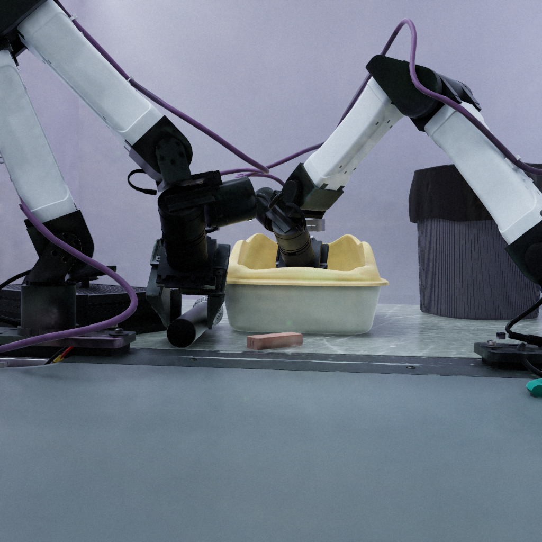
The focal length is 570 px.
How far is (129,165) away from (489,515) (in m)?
1.347

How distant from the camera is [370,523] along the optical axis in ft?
0.857

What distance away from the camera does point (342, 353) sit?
2.338ft

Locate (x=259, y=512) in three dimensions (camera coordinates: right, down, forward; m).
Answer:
(-0.005, 0.115, 0.270)

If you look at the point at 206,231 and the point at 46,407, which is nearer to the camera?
the point at 46,407

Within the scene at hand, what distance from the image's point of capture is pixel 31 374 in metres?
0.555

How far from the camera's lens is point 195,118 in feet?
4.771

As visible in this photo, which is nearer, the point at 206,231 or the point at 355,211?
the point at 206,231

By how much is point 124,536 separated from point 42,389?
0.938ft

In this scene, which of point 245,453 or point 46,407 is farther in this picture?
point 46,407

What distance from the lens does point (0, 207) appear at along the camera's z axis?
1120mm

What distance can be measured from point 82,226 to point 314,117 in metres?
0.903

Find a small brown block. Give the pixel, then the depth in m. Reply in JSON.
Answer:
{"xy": [290, 340], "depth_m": 0.754}

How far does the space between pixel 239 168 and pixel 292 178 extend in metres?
0.115

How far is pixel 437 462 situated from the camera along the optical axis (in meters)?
0.339

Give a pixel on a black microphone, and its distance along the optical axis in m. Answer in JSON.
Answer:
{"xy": [184, 326], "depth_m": 0.734}

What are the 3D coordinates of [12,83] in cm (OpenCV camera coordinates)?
(-29.3, -21.3, 64.3)

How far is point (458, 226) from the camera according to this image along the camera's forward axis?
1086 mm

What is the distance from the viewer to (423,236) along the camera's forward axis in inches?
46.62
